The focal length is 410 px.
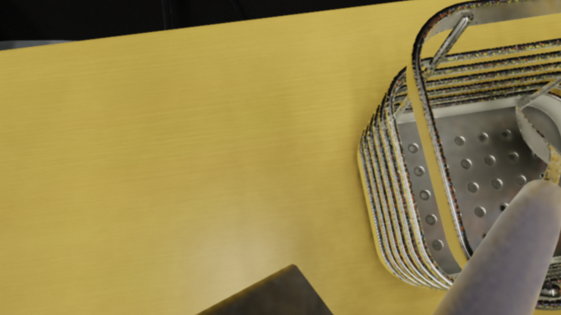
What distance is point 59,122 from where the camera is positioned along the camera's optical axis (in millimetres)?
209

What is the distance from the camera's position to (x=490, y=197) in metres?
0.18

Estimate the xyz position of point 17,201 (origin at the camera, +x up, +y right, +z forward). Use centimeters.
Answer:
(-2.1, -12.6, 19.9)

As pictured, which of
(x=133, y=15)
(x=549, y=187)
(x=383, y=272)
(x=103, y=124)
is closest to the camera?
(x=549, y=187)

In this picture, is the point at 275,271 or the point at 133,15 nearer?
the point at 275,271

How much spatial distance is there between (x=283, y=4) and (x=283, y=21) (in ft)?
1.87

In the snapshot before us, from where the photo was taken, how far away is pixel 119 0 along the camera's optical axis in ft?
2.79

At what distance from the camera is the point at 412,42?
8.53 inches

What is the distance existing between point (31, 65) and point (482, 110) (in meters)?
0.23

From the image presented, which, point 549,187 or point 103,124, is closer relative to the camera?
point 549,187

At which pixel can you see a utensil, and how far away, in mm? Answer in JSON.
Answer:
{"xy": [486, 296], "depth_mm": 64}

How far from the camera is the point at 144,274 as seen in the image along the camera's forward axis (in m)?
0.19

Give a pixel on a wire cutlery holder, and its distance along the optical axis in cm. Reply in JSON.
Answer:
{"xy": [467, 169], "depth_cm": 18.7}

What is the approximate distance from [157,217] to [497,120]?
0.17 meters

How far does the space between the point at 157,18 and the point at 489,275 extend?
3.125 feet

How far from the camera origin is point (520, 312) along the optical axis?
6.4 centimetres

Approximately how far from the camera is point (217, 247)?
0.629 ft

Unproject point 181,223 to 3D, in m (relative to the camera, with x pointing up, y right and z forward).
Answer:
(-0.031, -0.047, 0.195)

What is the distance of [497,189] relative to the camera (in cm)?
18.4
